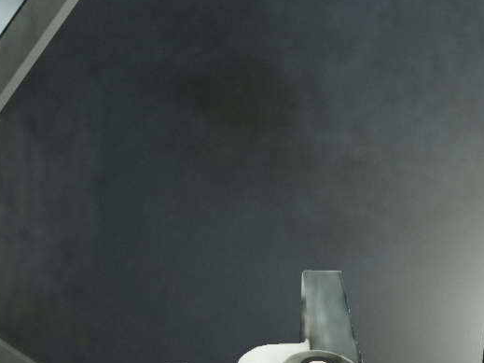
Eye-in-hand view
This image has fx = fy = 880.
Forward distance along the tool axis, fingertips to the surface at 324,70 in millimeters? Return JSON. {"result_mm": 309}
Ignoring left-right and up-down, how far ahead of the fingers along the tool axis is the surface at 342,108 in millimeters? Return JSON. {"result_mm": 306}
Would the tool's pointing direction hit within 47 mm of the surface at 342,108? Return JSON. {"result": true}
